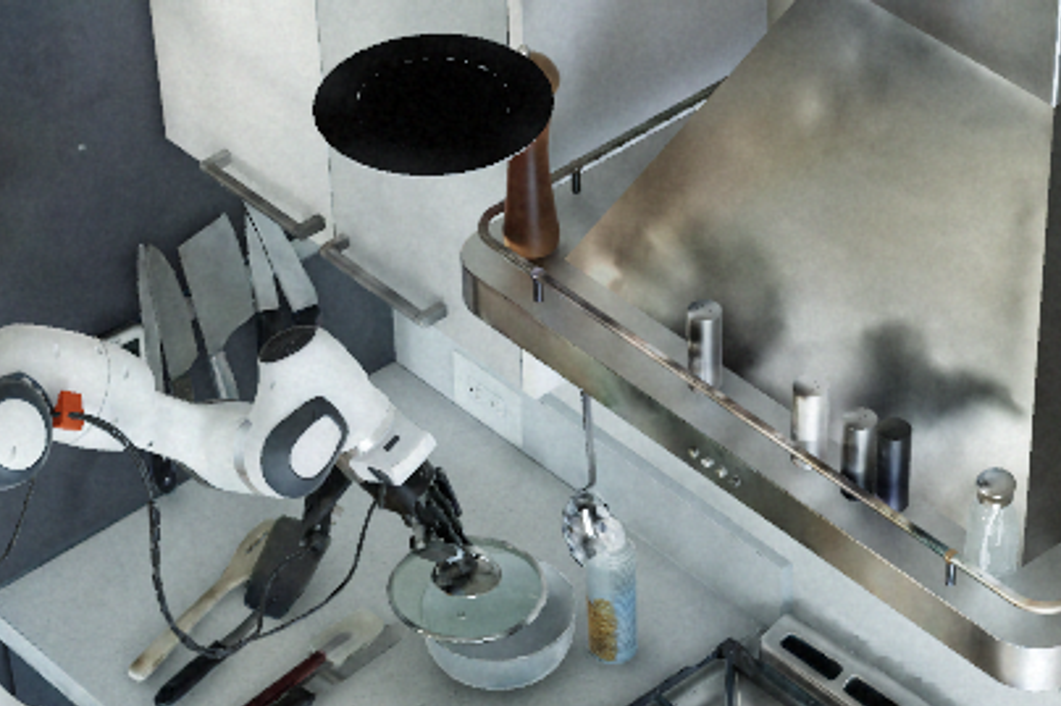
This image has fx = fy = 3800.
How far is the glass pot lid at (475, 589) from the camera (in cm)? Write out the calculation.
True size ≈ 17.4 cm
Edge pixels: (394, 612), (543, 571)
Size in the image = √((543 - 394)² + (612 - 571)²) = 155 px
Depth = focal length × true size / size in the image = 3800 × 17.4 / 155 = 426.6 cm
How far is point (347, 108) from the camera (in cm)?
235.3
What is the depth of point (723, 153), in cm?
342.7
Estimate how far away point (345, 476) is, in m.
4.078
